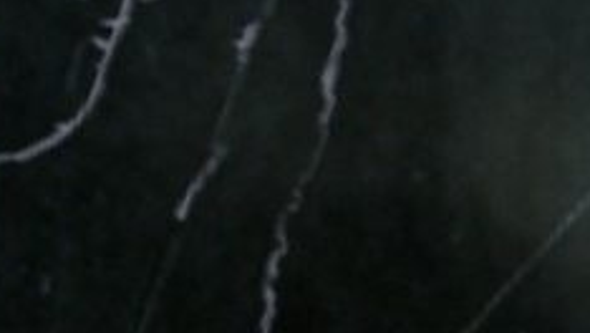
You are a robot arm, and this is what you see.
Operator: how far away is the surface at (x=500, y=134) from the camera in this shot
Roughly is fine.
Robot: About 11cm.
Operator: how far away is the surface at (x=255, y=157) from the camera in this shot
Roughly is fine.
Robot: About 11cm.
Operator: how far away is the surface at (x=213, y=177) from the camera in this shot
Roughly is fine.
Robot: About 11cm.
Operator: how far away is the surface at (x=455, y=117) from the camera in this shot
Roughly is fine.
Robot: About 11cm.
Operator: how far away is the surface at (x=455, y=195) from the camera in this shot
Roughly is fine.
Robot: About 11cm.
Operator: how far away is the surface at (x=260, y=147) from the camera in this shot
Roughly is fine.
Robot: About 11cm.
